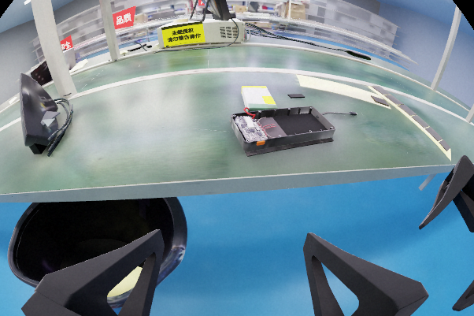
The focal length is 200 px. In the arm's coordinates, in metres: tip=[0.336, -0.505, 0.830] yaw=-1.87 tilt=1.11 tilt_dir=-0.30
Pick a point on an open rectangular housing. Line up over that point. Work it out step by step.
Open rectangular housing: pixel (251, 137)
Spot straight below the gripper: (231, 305)
Error right in the picture ≈ 0.024 m
Error up in the picture ≈ 0.182 m
Picture right, in the arm's axes = (cos(yaw), sin(yaw)) = (cos(-1.87), sin(-1.87)) = (-0.295, -0.956)
Picture up, in the arm's axes = (-sin(yaw), cos(yaw)) = (0.956, -0.295)
Move = error right × picture right + error up × picture up = 0.024 × (-0.295, -0.956) + 0.182 × (0.956, -0.295) = (0.167, -0.077) m
Goal = tip + move = (0.336, -0.505) + (0.167, -0.077) = (0.503, -0.582) m
Length of the move = √(0.167² + (-0.077)²) = 0.184 m
Already lined up (within 0.02 m)? 0.184 ≥ 0.02, so no
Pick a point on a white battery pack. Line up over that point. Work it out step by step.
White battery pack: pixel (264, 100)
Spot straight below the gripper: (231, 305)
Error right in the picture ≈ 0.055 m
Error up in the picture ≈ 0.299 m
Picture right, in the arm's axes = (cos(yaw), sin(yaw)) = (cos(-1.87), sin(-1.87)) = (-0.295, -0.956)
Picture up, in the arm's axes = (-sin(yaw), cos(yaw)) = (0.956, -0.295)
Move = error right × picture right + error up × picture up = 0.055 × (-0.295, -0.956) + 0.299 × (0.956, -0.295) = (0.270, -0.141) m
Goal = tip + move = (0.336, -0.505) + (0.270, -0.141) = (0.606, -0.646) m
Length of the move = √(0.270² + (-0.141)²) = 0.305 m
Already lined up (within 0.02 m)? 0.305 ≥ 0.02, so no
